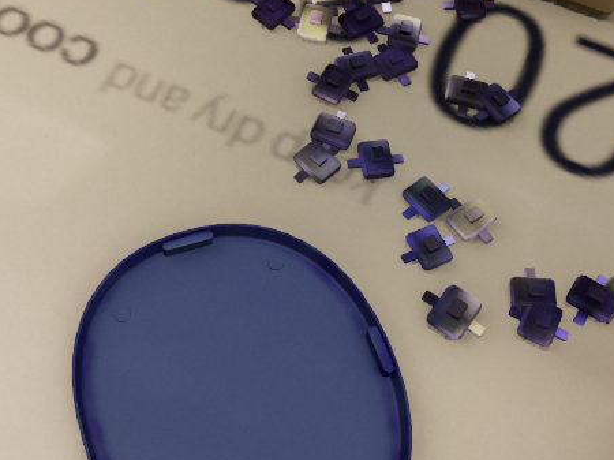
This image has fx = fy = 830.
The horizontal and vertical correction to target the small square button @ (x=456, y=300) is 5.2 cm to the right and 0.8 cm up.
Seen from the wrist camera, the surface at (x=450, y=325) is offset from the fingertips by 5.1 cm to the right.
Lining up the fingers on the surface at (x=115, y=311) means moving them 2.5 cm to the left and 0.6 cm up.
The surface at (x=115, y=311) sits 19.0 cm from the camera.
Along the tool axis, the small square button @ (x=456, y=300) sits beyond the tool tip by 6.2 cm.
Along where the gripper points, the separation between its tips and the surface at (x=450, y=325) is 5.9 cm.
